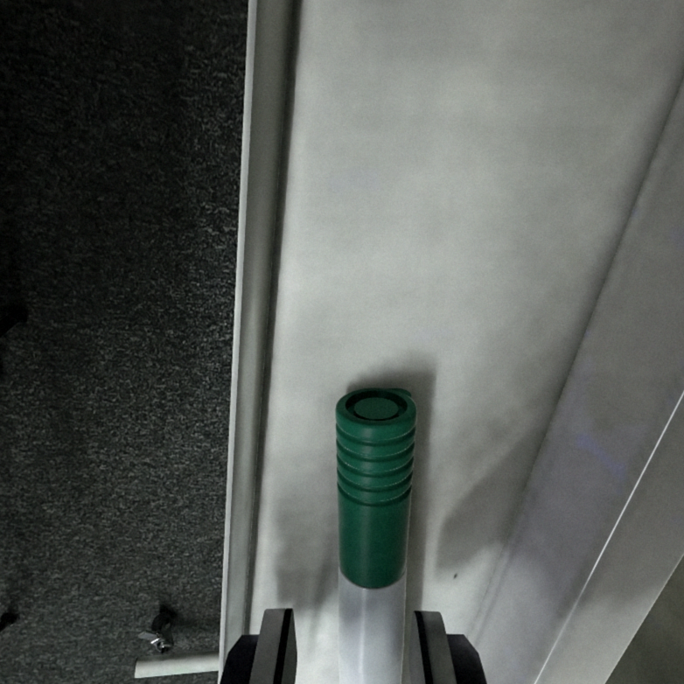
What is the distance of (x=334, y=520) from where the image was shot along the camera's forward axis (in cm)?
10.8

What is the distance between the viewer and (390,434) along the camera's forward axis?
82 mm

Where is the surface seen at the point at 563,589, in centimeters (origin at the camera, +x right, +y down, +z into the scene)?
(5.1, 5.7, 9.8)

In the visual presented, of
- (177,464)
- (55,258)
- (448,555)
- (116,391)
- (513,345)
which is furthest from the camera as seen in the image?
(177,464)

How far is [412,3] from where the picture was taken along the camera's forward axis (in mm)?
74

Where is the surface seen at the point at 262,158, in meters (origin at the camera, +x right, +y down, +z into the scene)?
(-0.012, -0.027, 0.072)

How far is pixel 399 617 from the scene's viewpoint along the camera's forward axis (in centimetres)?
10.3

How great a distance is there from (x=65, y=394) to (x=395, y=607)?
2.684ft

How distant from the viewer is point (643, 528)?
0.088 meters

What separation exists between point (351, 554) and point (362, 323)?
5.0 centimetres

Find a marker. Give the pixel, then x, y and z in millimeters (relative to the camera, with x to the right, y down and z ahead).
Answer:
[371,662], at (7, 79, 104)

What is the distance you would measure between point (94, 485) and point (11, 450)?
14.5 centimetres

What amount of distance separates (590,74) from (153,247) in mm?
712

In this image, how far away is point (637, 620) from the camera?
101 millimetres

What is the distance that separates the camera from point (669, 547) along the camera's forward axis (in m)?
0.093

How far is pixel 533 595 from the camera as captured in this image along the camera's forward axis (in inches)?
4.24

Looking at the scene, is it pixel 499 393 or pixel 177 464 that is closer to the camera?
pixel 499 393

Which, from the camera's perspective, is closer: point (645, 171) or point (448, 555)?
point (645, 171)
